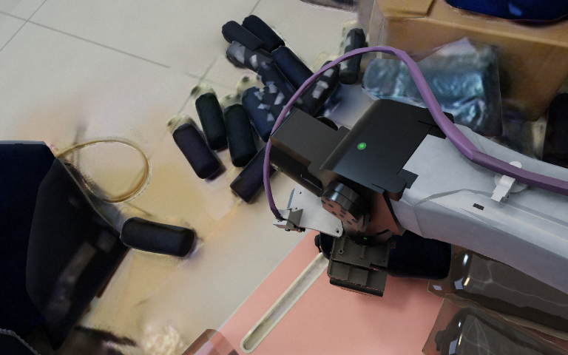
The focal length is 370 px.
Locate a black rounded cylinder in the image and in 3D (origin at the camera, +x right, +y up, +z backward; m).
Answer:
(162, 234), at (-0.271, -0.126, -0.820)

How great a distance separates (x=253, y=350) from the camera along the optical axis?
1.627ft

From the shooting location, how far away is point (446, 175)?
0.666ft

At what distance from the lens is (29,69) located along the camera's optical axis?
3.990 feet

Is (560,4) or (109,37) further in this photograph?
(109,37)

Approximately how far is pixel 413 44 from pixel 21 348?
0.917 meters

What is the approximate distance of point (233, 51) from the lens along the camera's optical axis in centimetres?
100.9

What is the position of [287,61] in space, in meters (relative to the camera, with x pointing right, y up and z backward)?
(0.009, 0.303, -0.955)

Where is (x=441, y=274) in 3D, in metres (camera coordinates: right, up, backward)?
(0.191, -0.118, -0.447)

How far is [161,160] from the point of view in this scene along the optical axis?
96.9cm

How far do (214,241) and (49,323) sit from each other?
36.6 cm

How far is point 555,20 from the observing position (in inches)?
25.61

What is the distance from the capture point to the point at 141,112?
3.440 feet

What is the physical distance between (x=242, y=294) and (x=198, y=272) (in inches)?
4.61

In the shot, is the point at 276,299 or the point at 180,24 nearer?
the point at 276,299

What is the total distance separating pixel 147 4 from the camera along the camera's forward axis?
1.238 meters

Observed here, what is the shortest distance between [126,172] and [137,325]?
15.36 inches

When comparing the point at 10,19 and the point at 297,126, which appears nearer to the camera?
the point at 297,126
